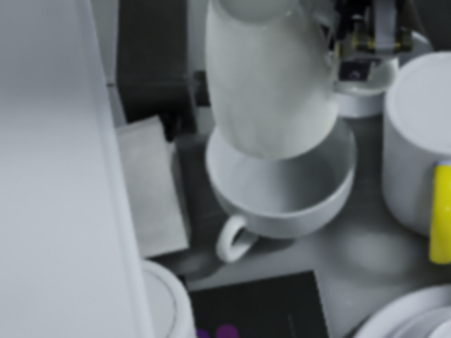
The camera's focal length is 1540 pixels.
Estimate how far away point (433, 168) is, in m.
0.95
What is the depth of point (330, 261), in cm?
100.3
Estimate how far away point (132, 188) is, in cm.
102.1
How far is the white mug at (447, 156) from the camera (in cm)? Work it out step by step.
Physical size ≈ 13.3 cm
Endpoints: (445, 263), (449, 52)
Size in the image = sqrt((449 - 445)^2 + (263 - 52)^2) = 211 px
Depth = focal length * physical size / size in the image = 1540 * 13.3 / 211 = 97.1 cm
